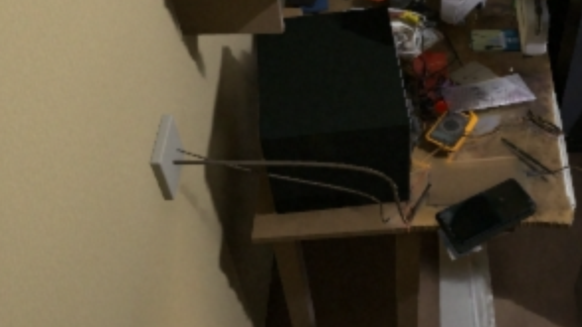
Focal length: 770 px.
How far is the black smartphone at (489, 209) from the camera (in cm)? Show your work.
True size ≈ 17.9 cm
Opposite edges: (447, 230), (526, 191)
Size in pixels = √((526 − 447)² + (230 − 191)²) = 88 px
Depth = focal length × true size ÷ size in pixels = 770 × 17.9 ÷ 88 = 156.6 cm
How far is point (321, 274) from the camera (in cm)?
225.3
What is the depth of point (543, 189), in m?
1.516
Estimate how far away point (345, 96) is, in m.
1.409
